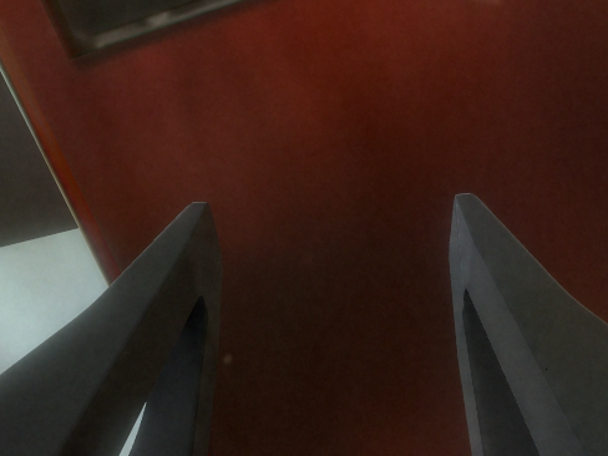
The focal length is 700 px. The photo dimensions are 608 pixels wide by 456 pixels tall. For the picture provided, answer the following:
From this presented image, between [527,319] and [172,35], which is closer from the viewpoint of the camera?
[527,319]

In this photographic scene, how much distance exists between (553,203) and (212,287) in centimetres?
13.1

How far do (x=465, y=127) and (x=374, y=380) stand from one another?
9.1 cm

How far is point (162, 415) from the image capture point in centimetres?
10.0

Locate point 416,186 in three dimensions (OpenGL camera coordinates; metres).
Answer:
(0.033, 0.012, -0.206)

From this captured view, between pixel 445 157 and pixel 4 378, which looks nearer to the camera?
pixel 4 378

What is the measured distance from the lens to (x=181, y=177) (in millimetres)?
209

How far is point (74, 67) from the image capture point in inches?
7.76

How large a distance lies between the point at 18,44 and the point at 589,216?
17.1cm

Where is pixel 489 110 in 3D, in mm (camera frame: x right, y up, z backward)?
(52, 33, -195)

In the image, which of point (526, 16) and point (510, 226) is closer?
point (526, 16)

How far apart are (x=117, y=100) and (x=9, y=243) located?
0.684m

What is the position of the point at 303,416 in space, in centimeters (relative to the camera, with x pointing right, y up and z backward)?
(0.0, -6.5, -24.4)

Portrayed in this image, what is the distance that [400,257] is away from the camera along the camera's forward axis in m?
0.216

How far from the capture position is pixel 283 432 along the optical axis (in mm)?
247

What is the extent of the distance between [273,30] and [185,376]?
115mm

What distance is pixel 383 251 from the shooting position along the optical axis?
215 mm

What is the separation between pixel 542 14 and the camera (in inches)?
7.23

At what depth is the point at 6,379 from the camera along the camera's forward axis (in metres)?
0.069

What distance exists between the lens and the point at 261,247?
217 millimetres

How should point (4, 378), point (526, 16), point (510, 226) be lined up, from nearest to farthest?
1. point (4, 378)
2. point (526, 16)
3. point (510, 226)

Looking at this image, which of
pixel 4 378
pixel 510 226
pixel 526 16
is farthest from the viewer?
pixel 510 226

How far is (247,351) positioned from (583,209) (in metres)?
0.115
